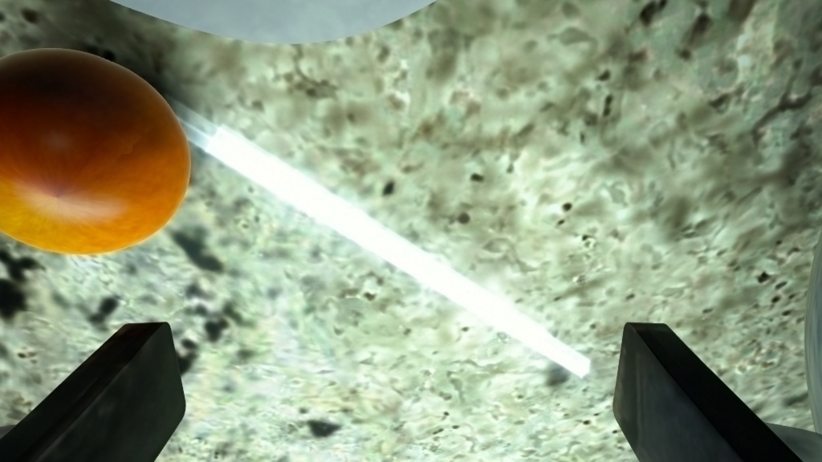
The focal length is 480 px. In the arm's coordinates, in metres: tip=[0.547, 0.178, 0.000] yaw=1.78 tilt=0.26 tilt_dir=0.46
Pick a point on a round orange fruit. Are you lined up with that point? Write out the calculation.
Round orange fruit: at (128, 143)
Spot straight below the gripper: (388, 160)
Error right in the picture ≈ -0.072 m
Error up in the picture ≈ 0.026 m
Picture right, in the arm's axes = (cos(yaw), sin(yaw)) = (cos(1.78), sin(1.78)) = (-0.208, 0.978)
Picture up, in the arm's axes = (-sin(yaw), cos(yaw)) = (-0.978, -0.208)
Move = error right × picture right + error up × picture up = -0.072 × (-0.208, 0.978) + 0.026 × (-0.978, -0.208) = (-0.010, -0.076) m
Goal = tip + move = (0.547, 0.178) + (-0.010, -0.076) = (0.537, 0.102) m
Distance to move = √((-0.010)² + (-0.076)²) = 0.077 m
Lined up (within 0.02 m)? 0.077 ≥ 0.02, so no
